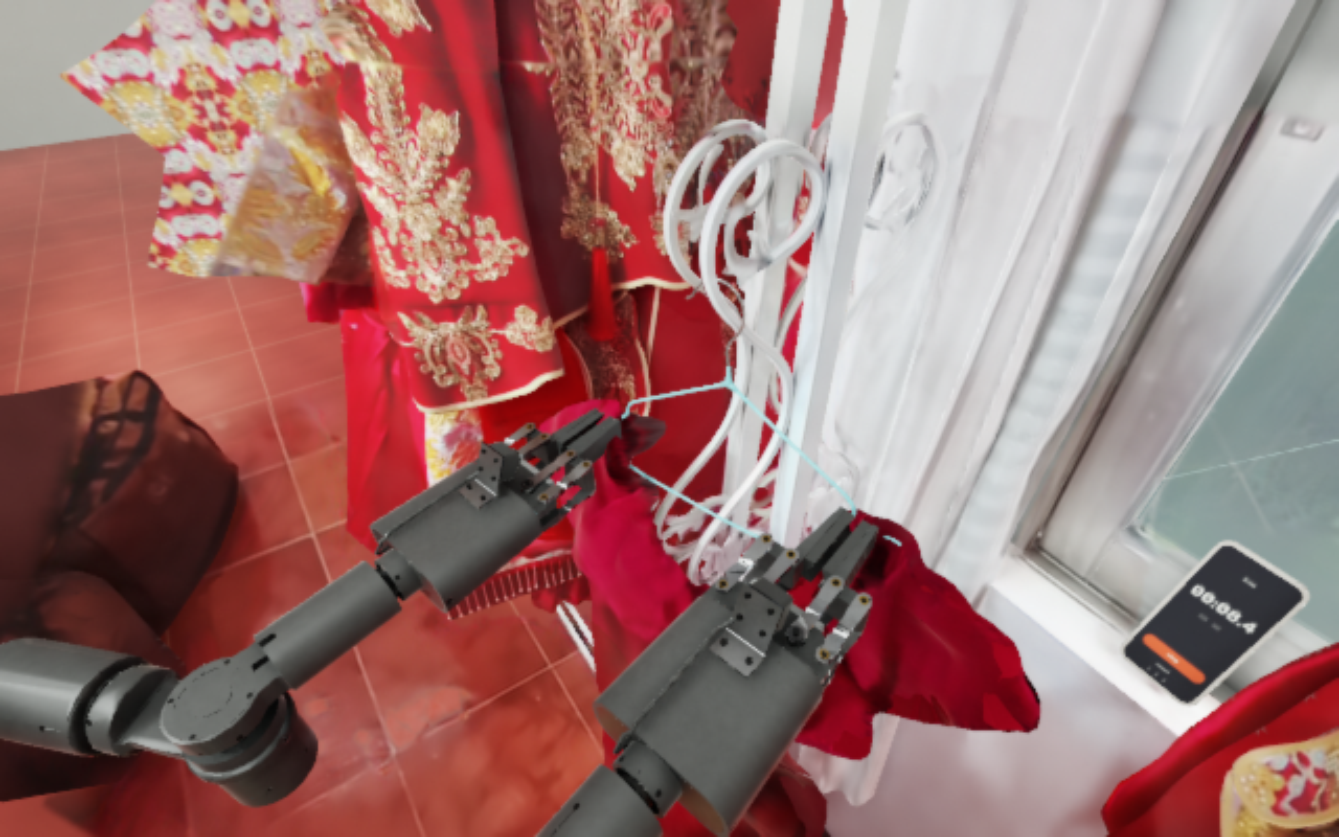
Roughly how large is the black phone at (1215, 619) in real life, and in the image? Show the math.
Physical size ≈ 16.9 cm
Edges: (1153, 682), (1271, 564)
Size in pixels = √((1271 − 1153)² + (682 − 564)²) = 167 px
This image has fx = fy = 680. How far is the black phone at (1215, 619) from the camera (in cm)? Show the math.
Depth = focal length × physical size / size in pixels = 680 × 16.9 / 167 = 68.8 cm
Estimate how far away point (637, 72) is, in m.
0.61
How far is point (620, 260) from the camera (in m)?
0.70
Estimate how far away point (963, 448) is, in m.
0.71
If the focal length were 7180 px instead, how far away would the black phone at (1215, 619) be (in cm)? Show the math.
Depth = focal length × physical size / size in pixels = 7180 × 16.9 / 167 = 726.6 cm
